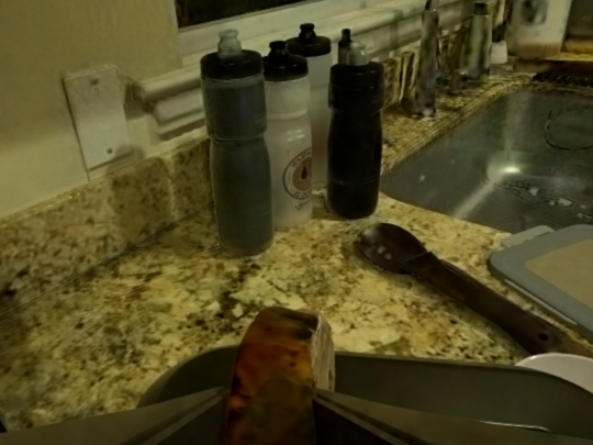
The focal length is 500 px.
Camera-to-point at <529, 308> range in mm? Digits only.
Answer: 525
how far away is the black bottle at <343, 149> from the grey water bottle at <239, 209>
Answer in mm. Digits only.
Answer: 159
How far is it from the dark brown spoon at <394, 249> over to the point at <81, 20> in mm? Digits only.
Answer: 443
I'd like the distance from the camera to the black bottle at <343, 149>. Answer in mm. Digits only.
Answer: 639
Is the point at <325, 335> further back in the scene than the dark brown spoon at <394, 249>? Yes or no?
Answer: No
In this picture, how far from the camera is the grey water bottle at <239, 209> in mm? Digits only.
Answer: 578
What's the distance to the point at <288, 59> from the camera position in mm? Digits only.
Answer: 576
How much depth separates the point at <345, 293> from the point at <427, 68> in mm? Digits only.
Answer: 472
